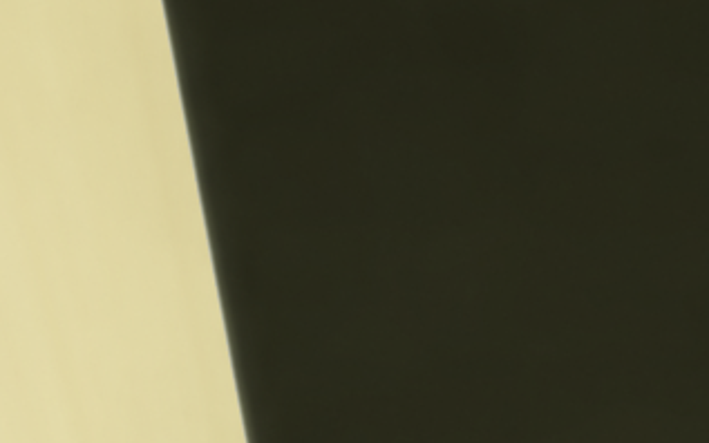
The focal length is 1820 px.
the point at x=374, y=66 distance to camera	16 centimeters
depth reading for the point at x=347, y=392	18 centimeters
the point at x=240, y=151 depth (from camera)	17 centimeters
